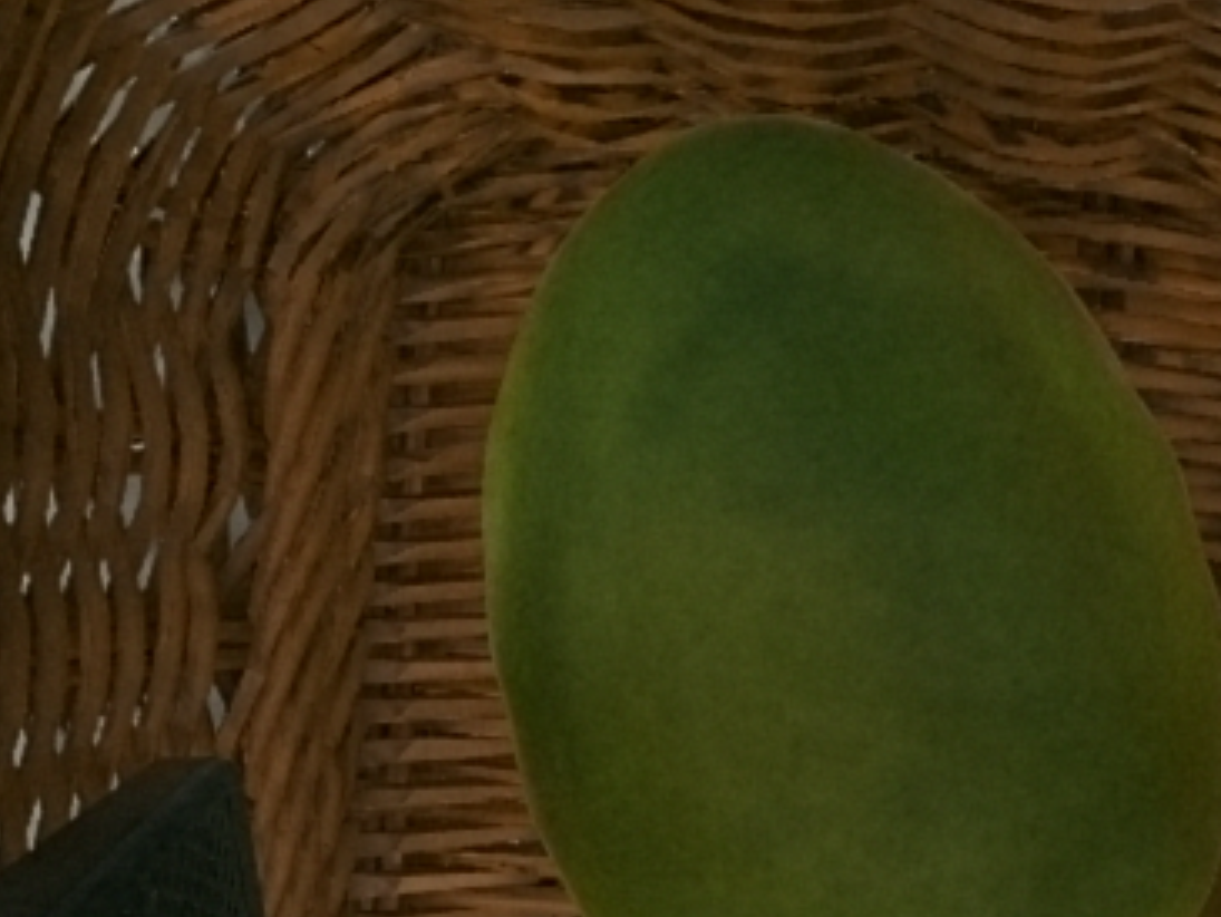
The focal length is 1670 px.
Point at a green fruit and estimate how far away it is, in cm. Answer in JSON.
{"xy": [958, 788], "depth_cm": 11.1}
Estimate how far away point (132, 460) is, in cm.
16.3
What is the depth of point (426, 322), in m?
0.179
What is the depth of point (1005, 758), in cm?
11.2
